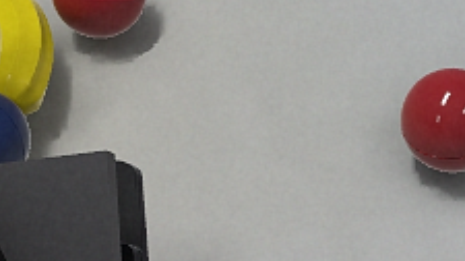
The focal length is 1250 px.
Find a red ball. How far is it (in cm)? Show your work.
Location: (461, 104)
Opposite edges: (452, 68), (452, 171)
Apparent size = 171 - 68 = 103 px
Physical size ≈ 3.4 cm
Depth = focal length · physical size / apparent size = 1250 · 3.4 / 103 = 41.3 cm
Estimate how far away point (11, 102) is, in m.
0.421
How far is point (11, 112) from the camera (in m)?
0.416
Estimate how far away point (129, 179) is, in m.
0.308
